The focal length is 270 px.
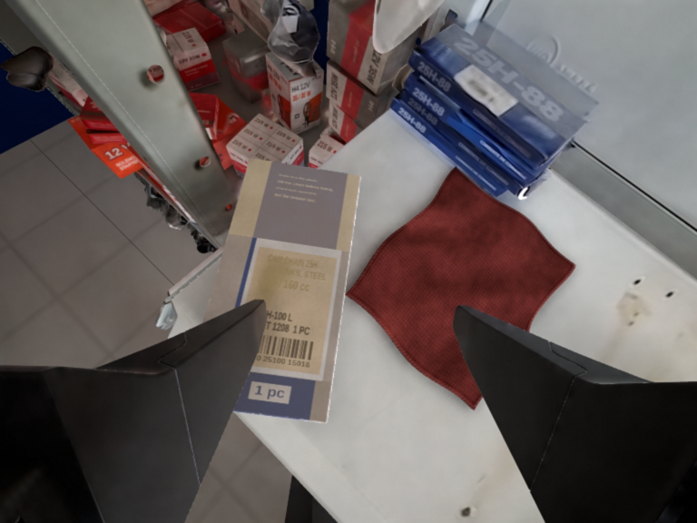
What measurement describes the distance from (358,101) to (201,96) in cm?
19.8

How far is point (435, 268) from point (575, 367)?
0.473 feet

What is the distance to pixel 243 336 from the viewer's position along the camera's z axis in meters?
0.087

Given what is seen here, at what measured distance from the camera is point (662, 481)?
0.045 meters

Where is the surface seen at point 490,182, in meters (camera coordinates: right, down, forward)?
(0.120, -0.066, 0.231)

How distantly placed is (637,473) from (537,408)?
21mm

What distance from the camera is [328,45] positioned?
0.295 meters

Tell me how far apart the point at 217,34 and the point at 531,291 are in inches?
25.72

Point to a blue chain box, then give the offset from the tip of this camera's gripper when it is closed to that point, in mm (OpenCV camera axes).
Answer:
(493, 91), offset (101, -146, 90)

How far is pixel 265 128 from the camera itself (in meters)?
0.379

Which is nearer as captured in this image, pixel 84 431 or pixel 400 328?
pixel 84 431

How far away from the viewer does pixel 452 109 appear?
0.211m

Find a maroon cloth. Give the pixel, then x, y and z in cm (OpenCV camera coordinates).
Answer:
(493,271), at (11.2, 0.8, 21.1)

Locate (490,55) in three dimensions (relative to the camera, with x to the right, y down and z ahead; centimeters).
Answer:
(11.1, -16.1, 21.4)

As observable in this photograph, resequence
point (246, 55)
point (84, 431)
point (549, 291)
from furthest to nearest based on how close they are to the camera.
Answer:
1. point (246, 55)
2. point (549, 291)
3. point (84, 431)

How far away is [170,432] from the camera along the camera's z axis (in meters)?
0.057

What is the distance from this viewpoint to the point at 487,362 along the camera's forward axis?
88 mm

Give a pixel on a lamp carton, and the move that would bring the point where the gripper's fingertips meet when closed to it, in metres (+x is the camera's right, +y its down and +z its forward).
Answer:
(347,122), offset (-0.007, -0.206, 0.252)

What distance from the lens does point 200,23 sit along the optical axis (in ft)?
1.598

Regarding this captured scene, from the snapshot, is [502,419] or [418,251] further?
[418,251]

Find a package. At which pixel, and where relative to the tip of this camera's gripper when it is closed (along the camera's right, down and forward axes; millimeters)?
[287,48], offset (-74, -263, 198)
